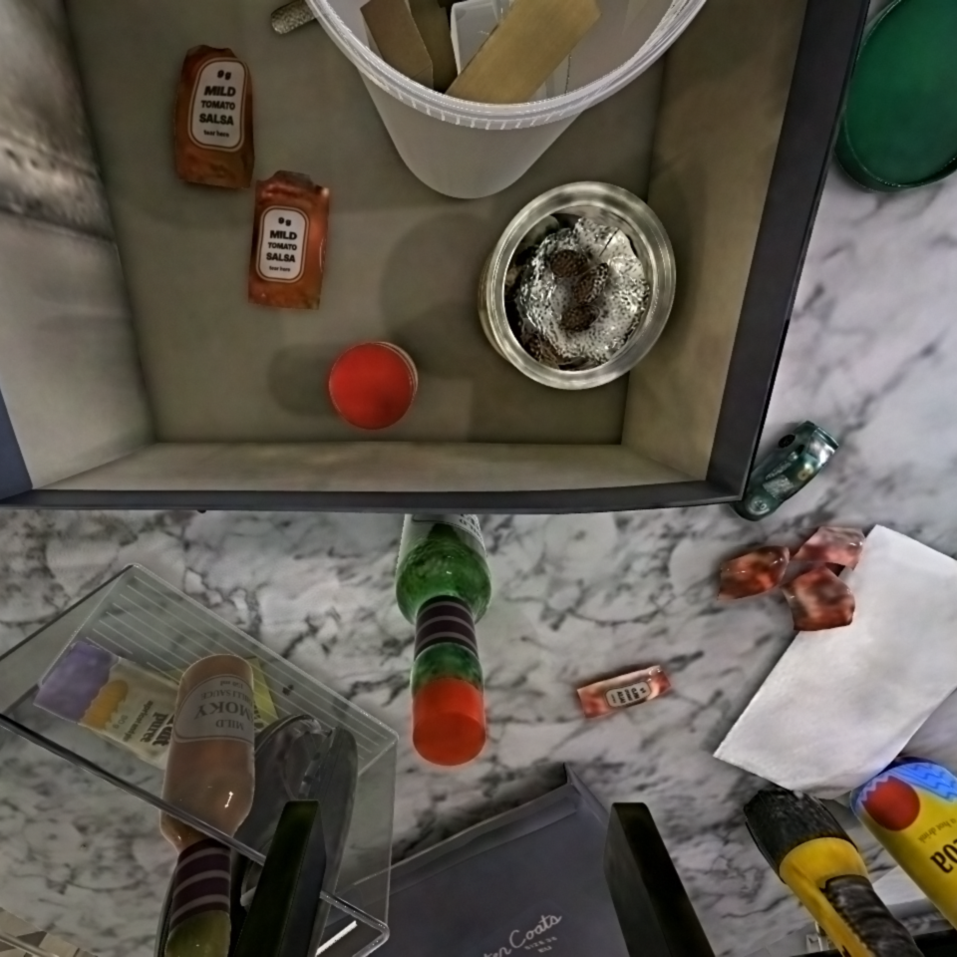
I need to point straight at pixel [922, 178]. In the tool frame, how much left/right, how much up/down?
You'd move 26 centimeters right and 18 centimeters up.

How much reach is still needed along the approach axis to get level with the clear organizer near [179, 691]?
It's 13 centimeters.

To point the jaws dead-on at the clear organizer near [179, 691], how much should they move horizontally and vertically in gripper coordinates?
Shift 16 centimeters left and 10 centimeters down.

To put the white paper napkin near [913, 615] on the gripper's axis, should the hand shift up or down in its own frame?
It's down.

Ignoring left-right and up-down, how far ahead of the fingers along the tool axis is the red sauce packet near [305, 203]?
Looks like 20 centimeters.

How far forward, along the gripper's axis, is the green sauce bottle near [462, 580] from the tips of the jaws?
I'd say 10 centimeters.

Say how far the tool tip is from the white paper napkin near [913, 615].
The gap is 42 centimeters.

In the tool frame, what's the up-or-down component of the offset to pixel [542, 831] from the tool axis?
Approximately 29 centimeters down.

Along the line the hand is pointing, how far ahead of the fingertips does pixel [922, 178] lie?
21 centimeters from the fingertips.

